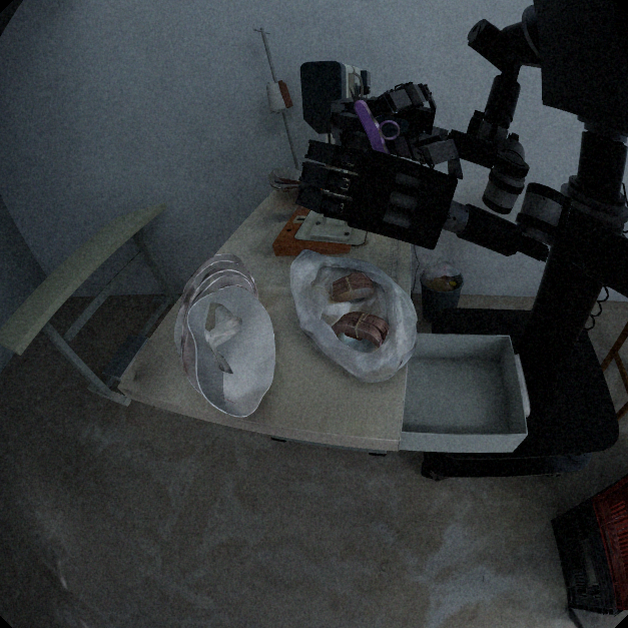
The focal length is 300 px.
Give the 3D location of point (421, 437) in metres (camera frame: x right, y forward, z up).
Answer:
(0.157, 0.394, -0.180)

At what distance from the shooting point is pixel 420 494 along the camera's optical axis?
91.1 cm

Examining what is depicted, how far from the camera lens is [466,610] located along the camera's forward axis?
1.762 ft

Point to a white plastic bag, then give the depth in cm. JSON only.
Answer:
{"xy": [319, 316], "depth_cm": 47.6}

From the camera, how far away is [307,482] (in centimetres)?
104.0

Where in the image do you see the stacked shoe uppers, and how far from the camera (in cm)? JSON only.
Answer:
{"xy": [243, 349], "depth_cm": 50.7}

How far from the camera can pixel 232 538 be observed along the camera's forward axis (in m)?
0.898

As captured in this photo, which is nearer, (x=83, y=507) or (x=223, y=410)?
(x=223, y=410)

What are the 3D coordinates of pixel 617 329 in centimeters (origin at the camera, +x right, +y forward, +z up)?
(179.2, 111.6, -8.8)

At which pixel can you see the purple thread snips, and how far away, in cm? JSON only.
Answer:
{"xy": [361, 107], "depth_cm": 35.6}

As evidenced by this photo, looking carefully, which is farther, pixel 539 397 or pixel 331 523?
pixel 331 523

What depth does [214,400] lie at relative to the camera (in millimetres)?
371

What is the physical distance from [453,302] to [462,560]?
1.139 meters

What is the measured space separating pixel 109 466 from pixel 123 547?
47.1cm

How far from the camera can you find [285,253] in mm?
738

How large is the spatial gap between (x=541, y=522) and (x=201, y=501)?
4.417ft

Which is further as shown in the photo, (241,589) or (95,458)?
(95,458)

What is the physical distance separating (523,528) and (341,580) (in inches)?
26.45

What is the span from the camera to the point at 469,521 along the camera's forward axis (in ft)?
2.563

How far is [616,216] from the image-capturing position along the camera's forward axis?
1.056 feet

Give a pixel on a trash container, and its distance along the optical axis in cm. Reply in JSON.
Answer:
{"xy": [442, 262], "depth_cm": 139.0}
